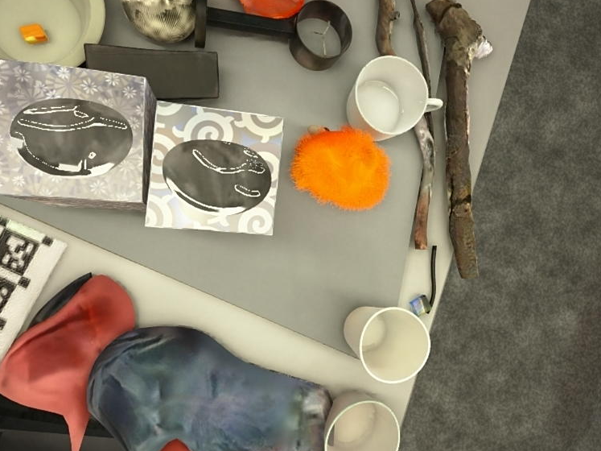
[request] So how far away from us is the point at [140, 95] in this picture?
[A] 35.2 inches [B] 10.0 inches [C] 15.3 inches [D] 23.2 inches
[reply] [C]
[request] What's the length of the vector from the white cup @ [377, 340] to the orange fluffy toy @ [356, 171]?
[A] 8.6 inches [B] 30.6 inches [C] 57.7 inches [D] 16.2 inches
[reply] [A]
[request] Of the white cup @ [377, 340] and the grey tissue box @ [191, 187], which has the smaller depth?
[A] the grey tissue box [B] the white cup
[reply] [A]
